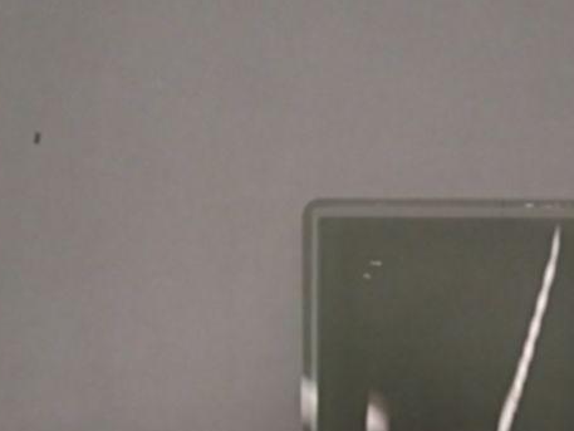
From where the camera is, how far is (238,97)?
0.13 m

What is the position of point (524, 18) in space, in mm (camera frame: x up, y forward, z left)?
(42, 128, -53)

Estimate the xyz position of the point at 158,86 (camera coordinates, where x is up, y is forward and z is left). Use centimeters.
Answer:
(2.8, 13.2, 2.9)

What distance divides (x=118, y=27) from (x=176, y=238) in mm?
48

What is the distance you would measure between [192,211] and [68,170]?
0.03 m

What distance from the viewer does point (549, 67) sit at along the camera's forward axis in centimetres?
12.8

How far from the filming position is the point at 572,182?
0.13m

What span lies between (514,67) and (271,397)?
9.9cm

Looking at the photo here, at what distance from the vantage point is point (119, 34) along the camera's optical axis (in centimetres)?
13.1

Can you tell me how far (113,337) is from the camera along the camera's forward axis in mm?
135

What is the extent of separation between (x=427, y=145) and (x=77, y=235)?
0.289ft

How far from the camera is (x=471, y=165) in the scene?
0.13 m

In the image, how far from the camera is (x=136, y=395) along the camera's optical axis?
13.6 cm

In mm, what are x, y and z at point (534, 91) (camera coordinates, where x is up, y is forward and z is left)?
(27, 128, -57)

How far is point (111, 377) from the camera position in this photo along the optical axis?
136 millimetres

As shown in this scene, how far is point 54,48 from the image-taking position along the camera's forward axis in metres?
0.13
